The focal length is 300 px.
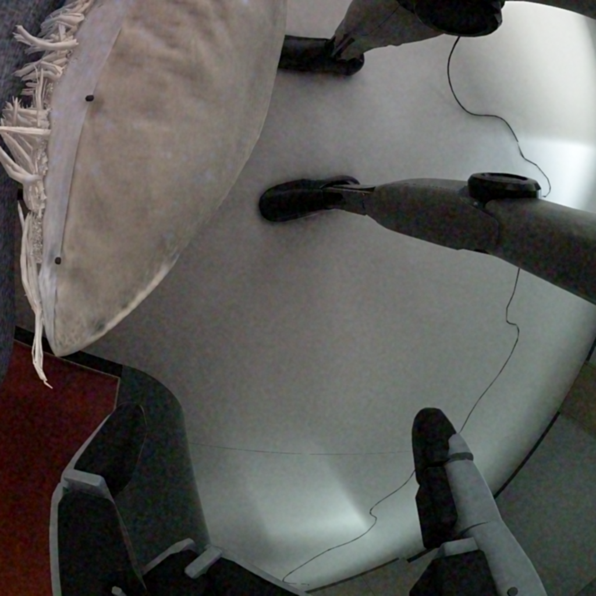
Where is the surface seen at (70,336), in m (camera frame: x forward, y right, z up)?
(0.119, -0.114, -0.019)

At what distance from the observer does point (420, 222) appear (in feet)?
1.077

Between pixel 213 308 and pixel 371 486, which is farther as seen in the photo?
pixel 371 486

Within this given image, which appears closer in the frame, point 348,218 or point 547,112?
point 348,218

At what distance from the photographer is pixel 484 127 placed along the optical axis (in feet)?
2.184

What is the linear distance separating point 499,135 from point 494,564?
3.500 ft

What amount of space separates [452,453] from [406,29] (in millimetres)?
410

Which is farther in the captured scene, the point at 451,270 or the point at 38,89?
the point at 451,270

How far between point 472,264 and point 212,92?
91.9 centimetres

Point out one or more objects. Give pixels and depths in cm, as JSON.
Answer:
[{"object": "fringed pillow", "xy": [152, 98], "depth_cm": 11.5}]

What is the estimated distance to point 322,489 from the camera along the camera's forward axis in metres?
0.958

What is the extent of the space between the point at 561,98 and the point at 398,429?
68.30 inches

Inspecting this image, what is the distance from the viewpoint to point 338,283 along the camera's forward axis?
0.648 m

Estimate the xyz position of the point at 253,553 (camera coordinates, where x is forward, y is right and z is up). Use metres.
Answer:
(1.016, -0.206, -1.184)

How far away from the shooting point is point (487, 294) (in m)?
0.929

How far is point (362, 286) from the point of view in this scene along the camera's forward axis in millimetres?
677

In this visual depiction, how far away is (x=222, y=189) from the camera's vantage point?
8.30 inches

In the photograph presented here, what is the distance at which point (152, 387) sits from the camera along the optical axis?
52.0 centimetres
